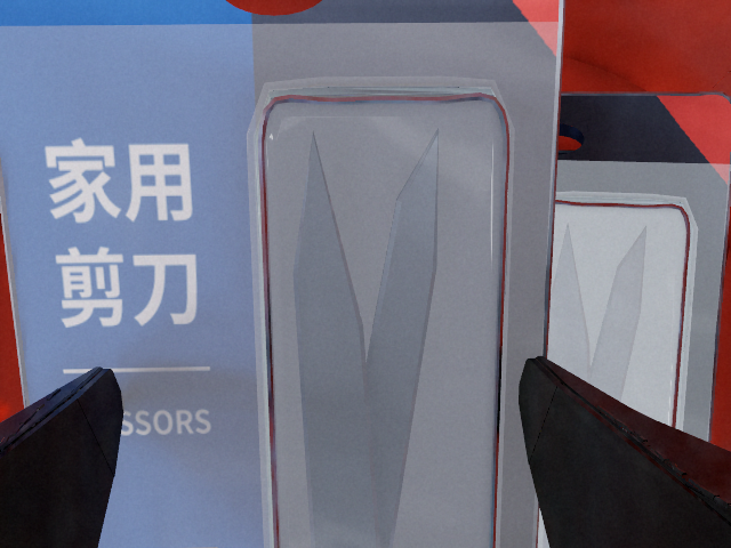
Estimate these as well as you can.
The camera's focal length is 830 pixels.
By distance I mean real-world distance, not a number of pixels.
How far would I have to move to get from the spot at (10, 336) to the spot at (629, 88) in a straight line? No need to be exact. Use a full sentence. From the spot at (10, 336) to the spot at (629, 88) it is 11 inches.
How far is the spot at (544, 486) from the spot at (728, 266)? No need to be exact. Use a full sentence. The 3D distance between the spot at (544, 486) and the spot at (728, 266) comes to 11 inches.
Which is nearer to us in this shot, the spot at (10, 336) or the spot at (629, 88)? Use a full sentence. Of the spot at (10, 336) and the spot at (629, 88), the shallower in depth is the spot at (10, 336).
